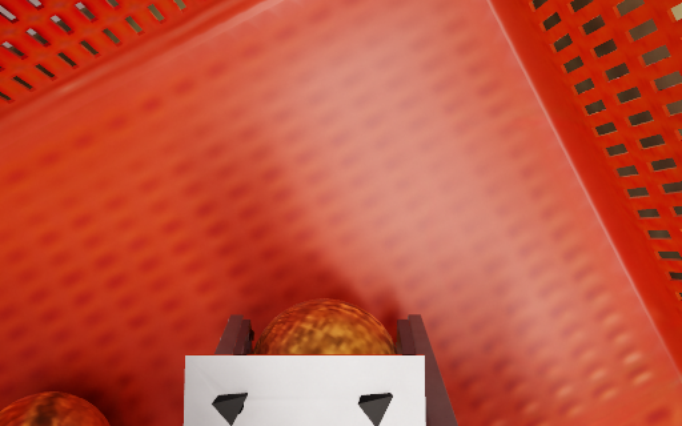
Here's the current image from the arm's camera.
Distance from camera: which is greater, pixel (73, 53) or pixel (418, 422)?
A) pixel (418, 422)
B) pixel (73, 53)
B) pixel (73, 53)

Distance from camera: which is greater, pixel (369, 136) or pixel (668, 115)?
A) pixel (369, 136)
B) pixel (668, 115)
A) pixel (369, 136)

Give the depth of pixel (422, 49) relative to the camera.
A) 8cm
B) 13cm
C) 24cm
C) 24cm

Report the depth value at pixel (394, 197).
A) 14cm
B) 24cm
B) 24cm

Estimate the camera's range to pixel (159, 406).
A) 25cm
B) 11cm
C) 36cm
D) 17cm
A) 25cm

